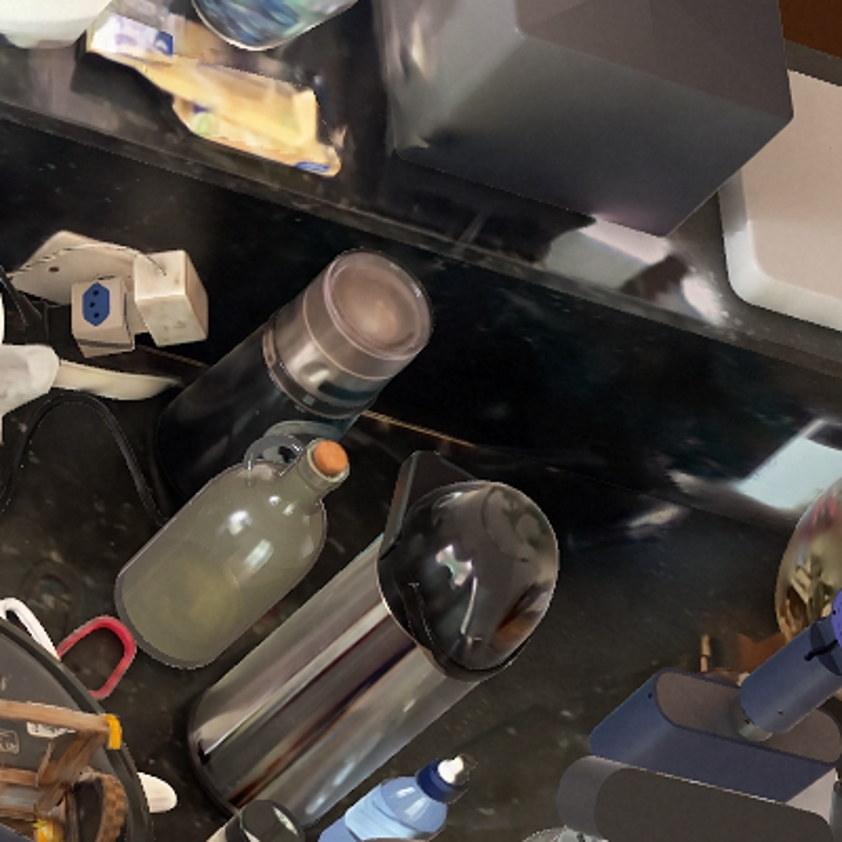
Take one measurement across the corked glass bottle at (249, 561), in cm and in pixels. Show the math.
True size ≈ 9.6 cm
Edges: (189, 500), (283, 595)
Size in pixels = √((283 − 189)² + (595 − 500)²) = 134 px
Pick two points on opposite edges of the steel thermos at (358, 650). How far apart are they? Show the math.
True size ≈ 12.4 cm
Edges: (305, 604), (435, 718)
Size in pixels = √((435 − 305)² + (718 − 604)²) = 173 px
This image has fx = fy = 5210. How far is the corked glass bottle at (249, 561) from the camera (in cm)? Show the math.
Depth = focal length × true size ÷ size in pixels = 5210 × 9.6 ÷ 134 = 373.3 cm
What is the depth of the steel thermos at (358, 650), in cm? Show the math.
Depth = focal length × true size ÷ size in pixels = 5210 × 12.4 ÷ 173 = 373.4 cm
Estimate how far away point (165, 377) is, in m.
3.915
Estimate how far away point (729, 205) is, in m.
4.037
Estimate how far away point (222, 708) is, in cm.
375.9
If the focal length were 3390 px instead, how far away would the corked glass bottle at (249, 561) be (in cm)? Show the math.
Depth = focal length × true size ÷ size in pixels = 3390 × 9.6 ÷ 134 = 242.9 cm
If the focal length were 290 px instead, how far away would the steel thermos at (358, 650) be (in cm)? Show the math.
Depth = focal length × true size ÷ size in pixels = 290 × 12.4 ÷ 173 = 20.8 cm
